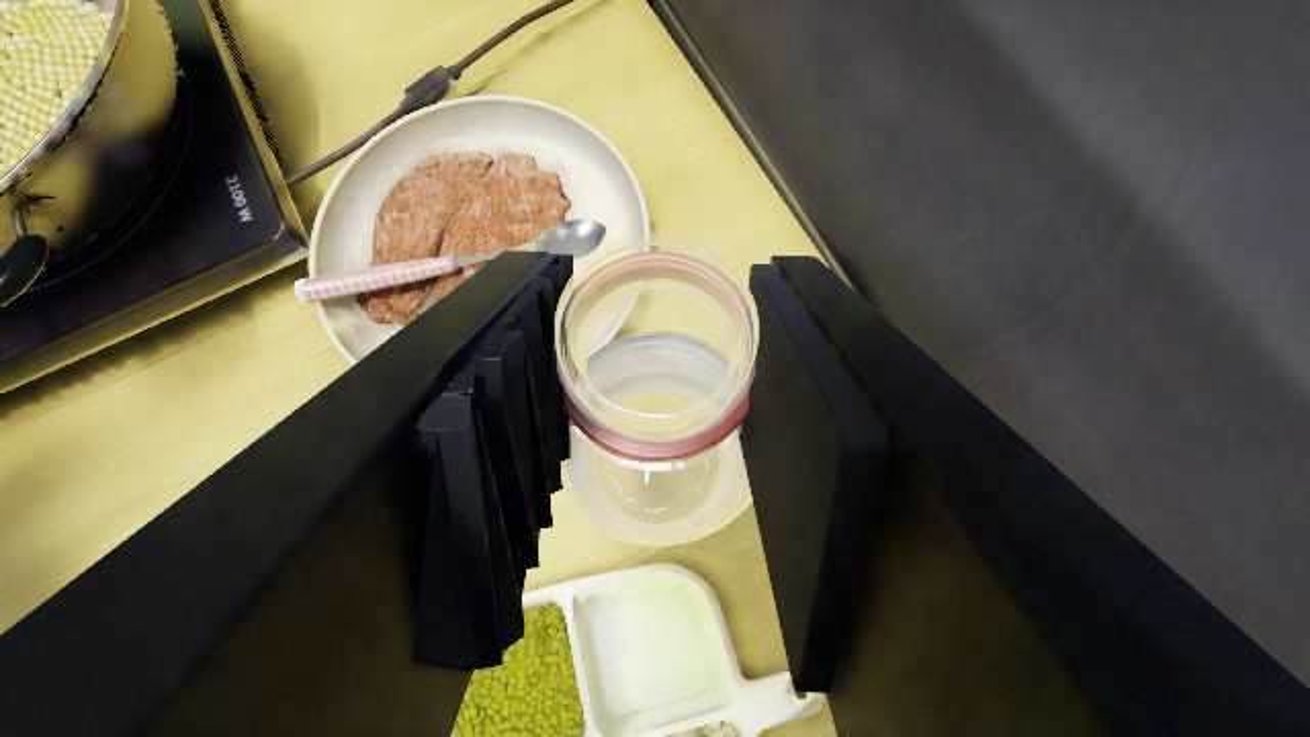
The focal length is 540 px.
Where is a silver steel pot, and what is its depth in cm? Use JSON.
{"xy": [91, 158], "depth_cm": 26.8}
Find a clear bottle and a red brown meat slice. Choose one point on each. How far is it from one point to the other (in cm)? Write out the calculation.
Clear bottle: at (668, 357), depth ≈ 19.7 cm
Red brown meat slice: at (508, 222), depth ≈ 35.4 cm
Offset in the image plane ≈ 13.7 cm
Depth offset = 35.4 − 19.7 = 15.7 cm
Distance = √(offset in the image plane² + depth offset²) = √(13.7² + 15.7²) = 20.8 cm
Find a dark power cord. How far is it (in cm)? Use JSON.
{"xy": [447, 78], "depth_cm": 36.7}
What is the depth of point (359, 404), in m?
0.037
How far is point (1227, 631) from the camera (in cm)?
2.1
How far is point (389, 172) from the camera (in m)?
0.370
